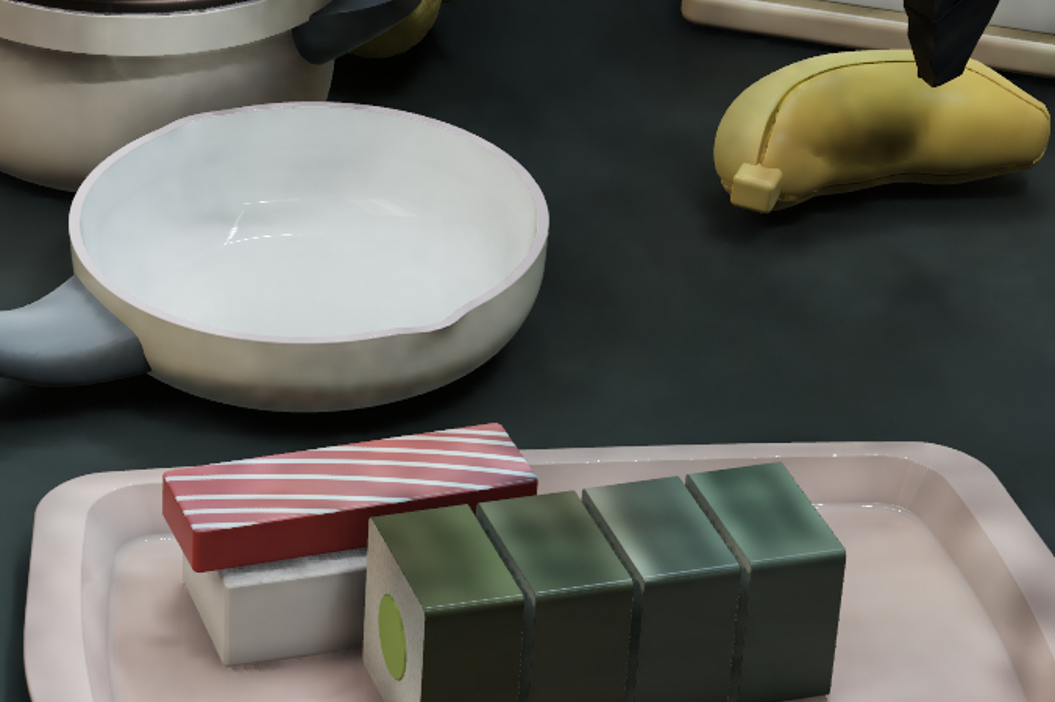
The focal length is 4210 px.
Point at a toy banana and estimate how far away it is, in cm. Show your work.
Pixel: (895, 139)
Edges: (868, 49), (889, 183)
Apparent span = sqrt((889 - 868)^2 + (183 - 49)^2) = 136 px
Real span: about 3.5 cm
Depth = focal length * real span / apparent span = 4210 * 3.5 / 136 = 108.3 cm
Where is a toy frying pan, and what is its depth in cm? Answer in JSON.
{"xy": [289, 205], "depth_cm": 105.5}
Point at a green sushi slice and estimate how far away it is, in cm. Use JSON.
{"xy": [465, 626], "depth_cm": 85.5}
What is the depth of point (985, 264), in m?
1.067
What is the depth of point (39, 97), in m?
1.051
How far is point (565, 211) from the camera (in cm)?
108.0
